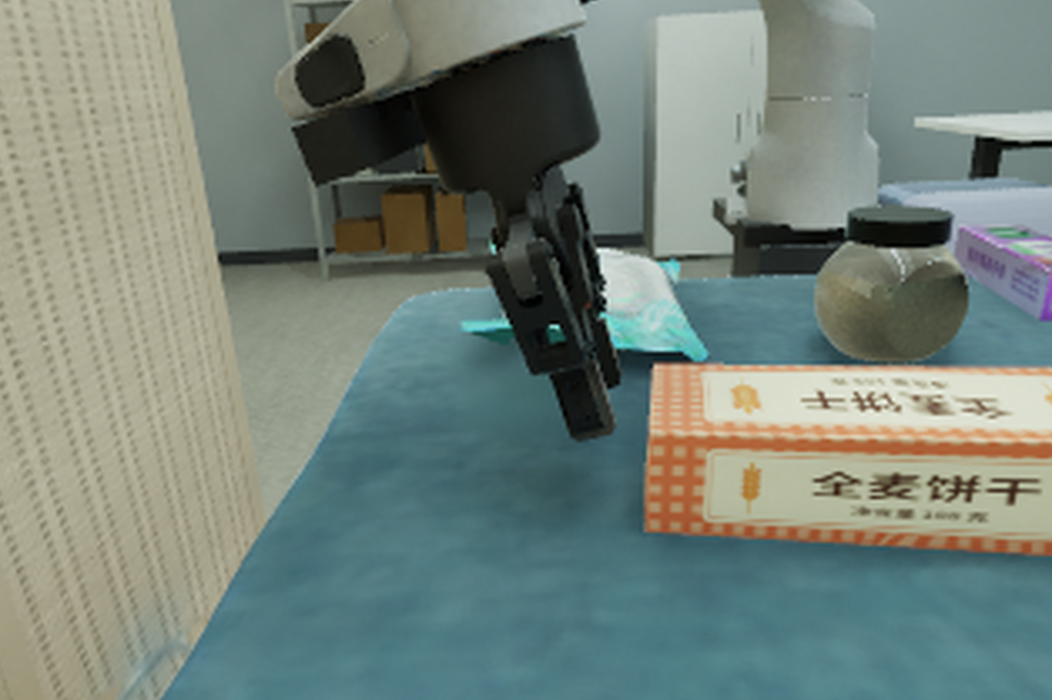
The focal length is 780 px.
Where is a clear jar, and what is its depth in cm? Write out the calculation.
Location: (902, 319)
Edges: (891, 247), (891, 360)
Span in pixels = 360 - 247 = 113 px
True span ≈ 7.5 cm
Depth = focal length * true span / span in pixels = 780 * 7.5 / 113 = 51.8 cm
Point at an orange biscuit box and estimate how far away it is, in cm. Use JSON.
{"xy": [943, 450], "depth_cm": 31.8}
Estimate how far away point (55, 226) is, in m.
0.75
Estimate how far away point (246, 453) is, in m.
1.14
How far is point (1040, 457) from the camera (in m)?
0.31
